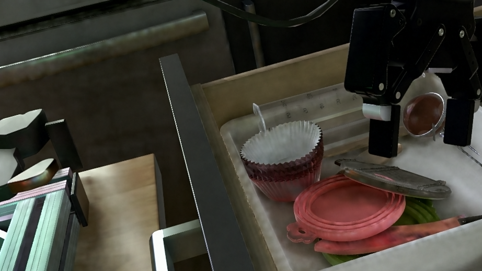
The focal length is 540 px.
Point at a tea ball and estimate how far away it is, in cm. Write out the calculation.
Location: (420, 108)
Endpoints: (421, 138), (425, 93)
Size in pixels = √((425 − 421)² + (138 − 93)²) = 45 px
Actual size ≈ 4.3 cm
Distance = focal length × actual size / size in pixels = 540 × 4.3 / 45 = 51.6 cm
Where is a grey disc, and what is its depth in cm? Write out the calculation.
Location: (404, 179)
Endpoints: (336, 165), (451, 193)
Size in pixels = √((451 − 336)² + (193 − 165)²) = 118 px
Actual size ≈ 10.2 cm
Distance = focal length × actual size / size in pixels = 540 × 10.2 / 118 = 46.7 cm
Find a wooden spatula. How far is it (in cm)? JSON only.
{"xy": [362, 140], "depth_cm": 54.5}
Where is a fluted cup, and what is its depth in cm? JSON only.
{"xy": [301, 146], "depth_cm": 51.0}
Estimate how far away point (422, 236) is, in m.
0.40
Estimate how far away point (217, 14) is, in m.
0.80
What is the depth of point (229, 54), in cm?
83.8
